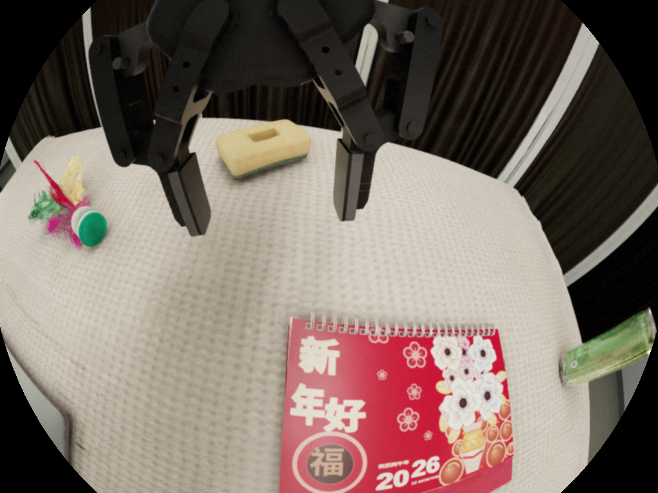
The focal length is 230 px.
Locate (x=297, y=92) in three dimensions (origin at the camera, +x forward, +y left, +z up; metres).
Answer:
(0.577, 0.093, 0.453)

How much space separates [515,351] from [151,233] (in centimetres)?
41.3

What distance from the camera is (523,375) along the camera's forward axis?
16.7 centimetres

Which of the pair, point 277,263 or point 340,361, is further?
point 277,263

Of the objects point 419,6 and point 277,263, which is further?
point 419,6

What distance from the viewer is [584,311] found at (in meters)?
0.553

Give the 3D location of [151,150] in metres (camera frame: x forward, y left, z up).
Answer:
(0.068, 0.070, 0.038)

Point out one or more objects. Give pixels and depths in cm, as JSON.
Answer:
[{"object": "feather shuttlecock", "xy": [84, 220], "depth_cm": 14.1}, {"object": "green can", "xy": [567, 359], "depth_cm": 16.2}, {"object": "red booklet", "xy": [374, 421], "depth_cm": 12.4}, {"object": "yellow sponge", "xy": [242, 156], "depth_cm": 23.0}]

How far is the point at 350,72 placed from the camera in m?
0.062

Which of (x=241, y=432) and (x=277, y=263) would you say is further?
(x=277, y=263)

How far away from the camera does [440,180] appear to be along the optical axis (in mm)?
330

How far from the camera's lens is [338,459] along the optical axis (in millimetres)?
105

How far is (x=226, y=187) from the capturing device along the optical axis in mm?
246

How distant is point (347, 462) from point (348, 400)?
1.79 inches

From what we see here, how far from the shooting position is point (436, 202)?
29.5 centimetres

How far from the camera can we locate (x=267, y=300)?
0.181m

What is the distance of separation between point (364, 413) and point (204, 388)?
115 millimetres

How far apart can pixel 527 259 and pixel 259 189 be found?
0.400 metres
